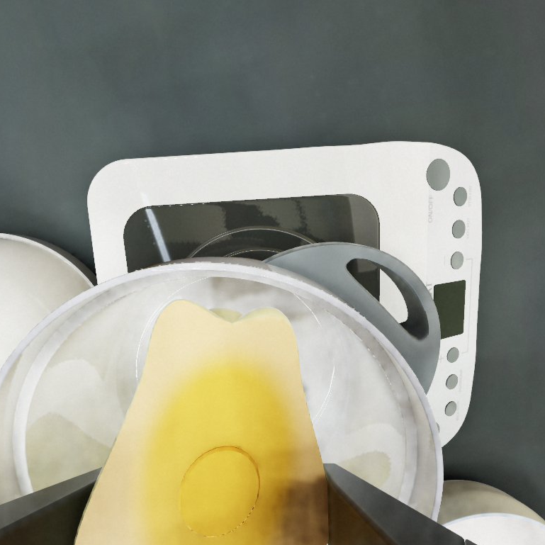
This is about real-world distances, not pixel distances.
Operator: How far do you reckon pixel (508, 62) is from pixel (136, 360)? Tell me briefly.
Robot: Around 24.2 cm, point to point.
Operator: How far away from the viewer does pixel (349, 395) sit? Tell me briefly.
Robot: That's 11.8 cm.
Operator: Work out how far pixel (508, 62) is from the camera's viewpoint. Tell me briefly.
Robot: I'd say 13.6 cm.
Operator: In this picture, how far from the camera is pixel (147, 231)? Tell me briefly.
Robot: Somewhere near 11.1 cm.
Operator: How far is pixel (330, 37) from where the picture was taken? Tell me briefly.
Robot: Estimated at 13.0 cm.
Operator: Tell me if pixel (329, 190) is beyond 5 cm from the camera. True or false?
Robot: true
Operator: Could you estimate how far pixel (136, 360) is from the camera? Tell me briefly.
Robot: About 11.9 cm.
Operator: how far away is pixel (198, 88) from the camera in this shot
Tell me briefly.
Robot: I'd say 13.2 cm.
